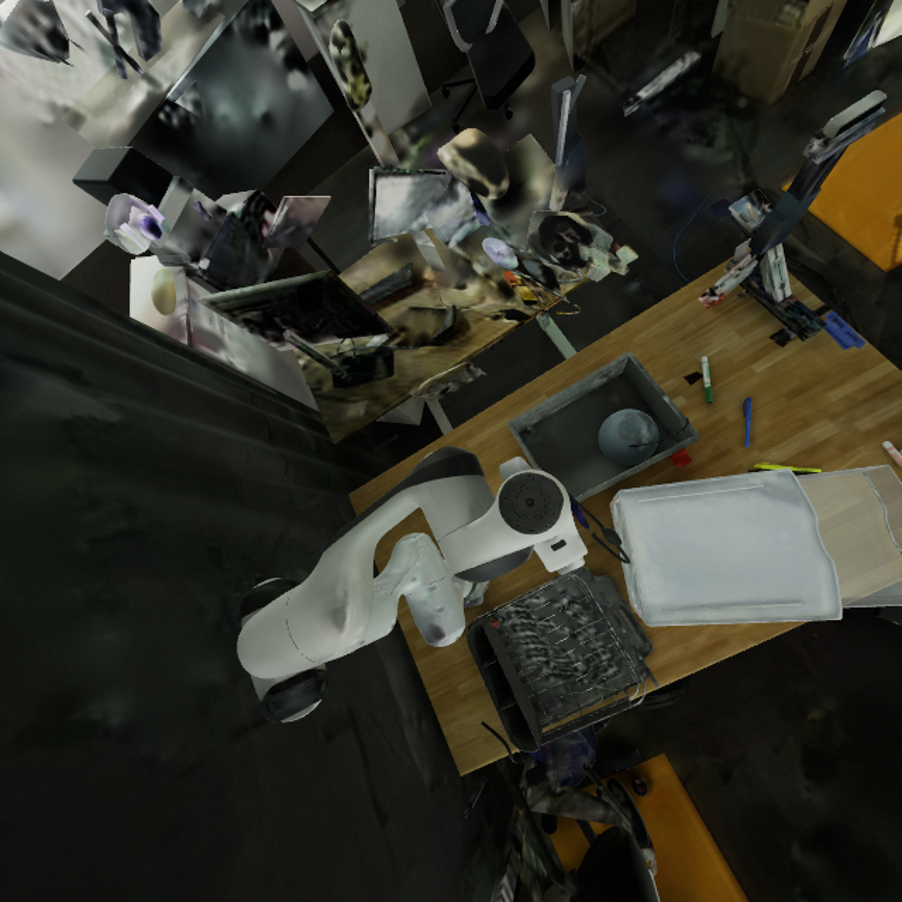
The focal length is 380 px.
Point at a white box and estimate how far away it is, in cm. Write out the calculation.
Pixel: (795, 565)
Opposite edges: (755, 472), (761, 622)
Apparent span = sqrt((761 - 755)^2 + (622 - 472)^2) = 150 px
Real span ≈ 27.7 cm
Distance from the camera = focal length * real span / apparent span = 380 * 27.7 / 150 = 70.2 cm
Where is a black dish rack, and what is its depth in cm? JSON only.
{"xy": [585, 722], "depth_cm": 90.2}
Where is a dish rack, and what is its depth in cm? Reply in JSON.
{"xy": [484, 643], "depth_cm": 105.5}
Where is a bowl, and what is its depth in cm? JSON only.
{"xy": [622, 429], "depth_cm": 101.8}
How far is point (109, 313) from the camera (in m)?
1.021
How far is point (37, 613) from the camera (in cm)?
51.6
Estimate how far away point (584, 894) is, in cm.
107.9
